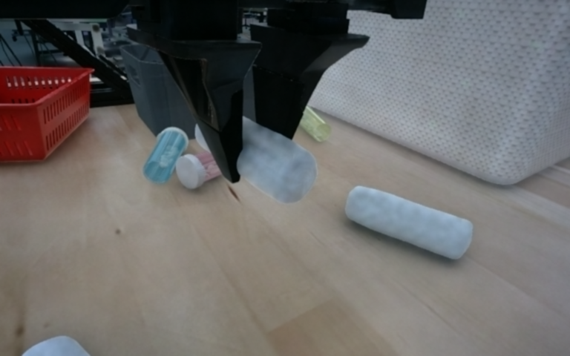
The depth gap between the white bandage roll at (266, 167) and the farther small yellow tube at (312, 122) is 9.2 inches.
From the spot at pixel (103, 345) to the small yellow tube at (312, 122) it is 11.3 inches.
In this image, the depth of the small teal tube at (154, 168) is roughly 10.5 inches.
